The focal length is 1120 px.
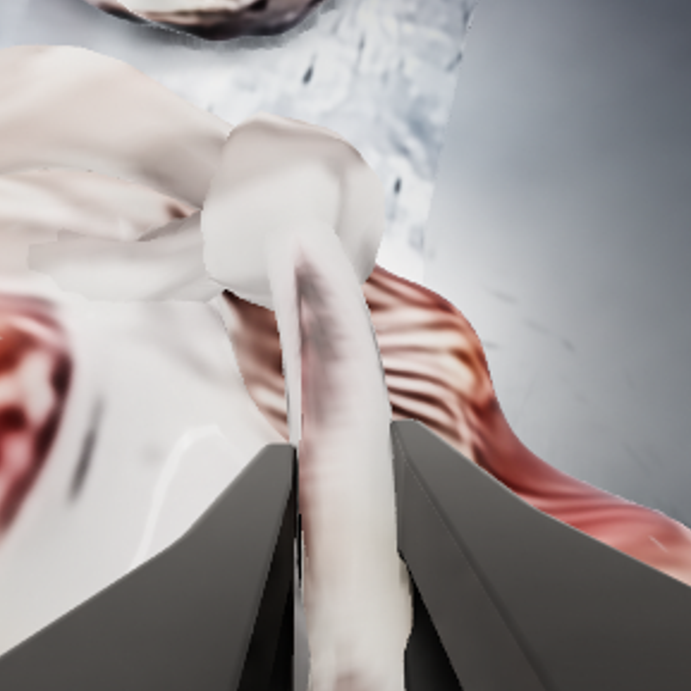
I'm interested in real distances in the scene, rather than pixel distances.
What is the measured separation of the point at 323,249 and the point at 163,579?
0.058 m

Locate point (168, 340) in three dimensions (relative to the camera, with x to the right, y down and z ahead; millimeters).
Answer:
(-22, -1, 141)

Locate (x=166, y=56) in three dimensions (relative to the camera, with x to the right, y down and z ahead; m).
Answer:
(-0.061, -0.098, 0.383)

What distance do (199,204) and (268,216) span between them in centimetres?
1.6

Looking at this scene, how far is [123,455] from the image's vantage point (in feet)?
0.439

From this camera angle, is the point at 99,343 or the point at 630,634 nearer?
the point at 630,634

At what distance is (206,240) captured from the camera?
0.135 metres

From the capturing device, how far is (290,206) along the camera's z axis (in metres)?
0.129

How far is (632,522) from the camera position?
6.60 inches

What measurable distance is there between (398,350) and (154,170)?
0.058 meters

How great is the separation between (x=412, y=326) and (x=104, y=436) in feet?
0.228

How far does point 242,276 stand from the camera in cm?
13.4

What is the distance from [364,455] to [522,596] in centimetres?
4.6

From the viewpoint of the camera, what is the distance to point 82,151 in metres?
0.142

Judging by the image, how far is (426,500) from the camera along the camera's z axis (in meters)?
0.084

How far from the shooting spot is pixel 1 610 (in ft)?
0.410

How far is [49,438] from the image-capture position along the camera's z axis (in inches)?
5.05

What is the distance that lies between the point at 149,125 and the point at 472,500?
0.240ft

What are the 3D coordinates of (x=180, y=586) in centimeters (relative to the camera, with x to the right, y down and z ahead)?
(-1.1, 1.5, 7.1)
